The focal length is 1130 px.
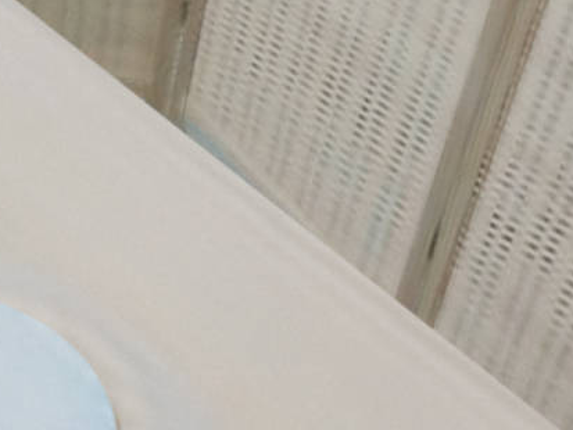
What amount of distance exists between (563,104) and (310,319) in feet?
2.91

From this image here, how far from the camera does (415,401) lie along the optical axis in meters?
0.20

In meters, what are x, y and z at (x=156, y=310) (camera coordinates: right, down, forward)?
(-0.023, 0.017, 0.212)

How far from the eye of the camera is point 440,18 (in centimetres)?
118.0

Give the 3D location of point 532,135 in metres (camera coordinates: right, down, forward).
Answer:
(0.245, -0.079, 1.102)

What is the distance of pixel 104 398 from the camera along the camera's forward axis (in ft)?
0.62

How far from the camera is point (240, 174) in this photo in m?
1.50

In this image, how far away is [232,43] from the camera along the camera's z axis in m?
1.45

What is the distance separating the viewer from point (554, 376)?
3.638 feet

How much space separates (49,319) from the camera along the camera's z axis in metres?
0.20

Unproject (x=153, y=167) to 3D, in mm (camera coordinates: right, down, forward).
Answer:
(-29, -11, 250)

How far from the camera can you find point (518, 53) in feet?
3.62

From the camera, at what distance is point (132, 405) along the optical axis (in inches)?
7.52
